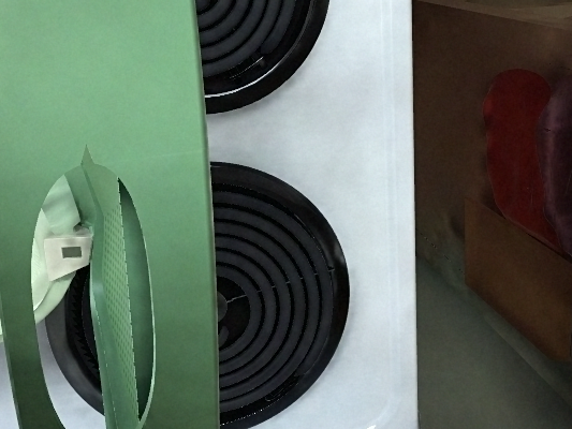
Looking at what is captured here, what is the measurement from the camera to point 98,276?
0.307 meters

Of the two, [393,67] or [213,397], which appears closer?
[213,397]

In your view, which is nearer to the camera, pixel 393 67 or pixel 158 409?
pixel 158 409

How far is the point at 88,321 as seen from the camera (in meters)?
0.562

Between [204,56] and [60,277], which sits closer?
[60,277]

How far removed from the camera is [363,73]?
55.3 centimetres

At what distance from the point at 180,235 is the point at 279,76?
1.447 ft

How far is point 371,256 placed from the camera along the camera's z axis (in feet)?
1.984

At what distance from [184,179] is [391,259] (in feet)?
1.687

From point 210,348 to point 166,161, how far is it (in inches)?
1.28

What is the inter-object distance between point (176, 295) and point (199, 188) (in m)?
0.017

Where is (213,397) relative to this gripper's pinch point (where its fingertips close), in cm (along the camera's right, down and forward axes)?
(-0.7, 1.2, 2.1)

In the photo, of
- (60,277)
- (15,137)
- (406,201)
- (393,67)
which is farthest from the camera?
(406,201)

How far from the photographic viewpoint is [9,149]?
3.60 inches

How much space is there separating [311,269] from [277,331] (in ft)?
0.199

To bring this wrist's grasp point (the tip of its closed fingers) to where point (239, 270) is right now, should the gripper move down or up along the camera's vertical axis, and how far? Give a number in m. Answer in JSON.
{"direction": "down", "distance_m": 0.029}

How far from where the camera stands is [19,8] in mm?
90

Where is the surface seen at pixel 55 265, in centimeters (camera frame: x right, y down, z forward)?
(-10.0, 2.2, 31.0)

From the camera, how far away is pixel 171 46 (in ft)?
0.334

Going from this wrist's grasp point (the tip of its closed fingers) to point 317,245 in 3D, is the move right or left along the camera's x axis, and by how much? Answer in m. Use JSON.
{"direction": "right", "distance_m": 0.032}

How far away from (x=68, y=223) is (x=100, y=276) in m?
0.027

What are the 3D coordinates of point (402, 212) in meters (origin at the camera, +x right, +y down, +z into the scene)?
(0.097, -0.001, 0.592)

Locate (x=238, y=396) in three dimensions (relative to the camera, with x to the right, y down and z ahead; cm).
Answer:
(-4.2, 16.0, 63.0)

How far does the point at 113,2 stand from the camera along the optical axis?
0.097 meters

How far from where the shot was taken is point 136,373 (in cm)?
12.6

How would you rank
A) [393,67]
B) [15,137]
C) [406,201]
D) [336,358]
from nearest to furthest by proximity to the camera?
[15,137] → [393,67] → [406,201] → [336,358]

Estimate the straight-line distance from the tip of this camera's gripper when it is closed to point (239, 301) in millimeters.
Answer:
528
